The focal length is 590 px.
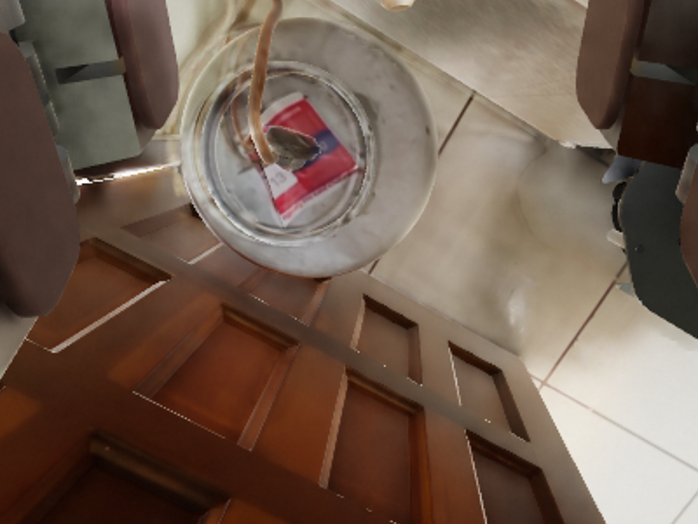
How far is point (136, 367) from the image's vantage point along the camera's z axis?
0.51m

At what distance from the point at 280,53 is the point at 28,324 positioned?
713 mm

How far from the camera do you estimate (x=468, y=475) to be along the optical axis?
24.44 inches

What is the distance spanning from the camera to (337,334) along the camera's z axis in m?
0.81

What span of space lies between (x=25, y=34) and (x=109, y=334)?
1.559 feet

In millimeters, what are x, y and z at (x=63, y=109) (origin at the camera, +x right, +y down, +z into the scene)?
(-49, -26, 108)

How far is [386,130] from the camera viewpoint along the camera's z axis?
2.427 feet

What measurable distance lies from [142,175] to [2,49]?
3.314 feet

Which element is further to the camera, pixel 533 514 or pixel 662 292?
pixel 662 292

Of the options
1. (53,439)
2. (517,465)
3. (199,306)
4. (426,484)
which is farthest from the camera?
(517,465)

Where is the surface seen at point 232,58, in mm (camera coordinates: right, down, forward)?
(-140, -248, 749)

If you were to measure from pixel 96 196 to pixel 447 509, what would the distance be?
1.999 ft

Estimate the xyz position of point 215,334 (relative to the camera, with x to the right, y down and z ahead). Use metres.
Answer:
(-0.147, 0.081, 0.667)

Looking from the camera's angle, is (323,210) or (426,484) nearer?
(426,484)

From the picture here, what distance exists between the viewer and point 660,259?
867mm

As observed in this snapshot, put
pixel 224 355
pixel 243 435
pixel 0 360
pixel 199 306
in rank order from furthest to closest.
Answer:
pixel 199 306 > pixel 224 355 > pixel 243 435 > pixel 0 360

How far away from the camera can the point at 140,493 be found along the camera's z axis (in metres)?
0.41

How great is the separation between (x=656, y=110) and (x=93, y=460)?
0.41 metres

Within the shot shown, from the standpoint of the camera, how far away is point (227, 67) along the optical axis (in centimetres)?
75.0

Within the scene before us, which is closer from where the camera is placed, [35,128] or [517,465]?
[35,128]

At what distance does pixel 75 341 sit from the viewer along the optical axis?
0.50 m

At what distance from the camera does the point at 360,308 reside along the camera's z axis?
959 millimetres

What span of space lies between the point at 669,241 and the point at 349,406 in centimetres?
55.0
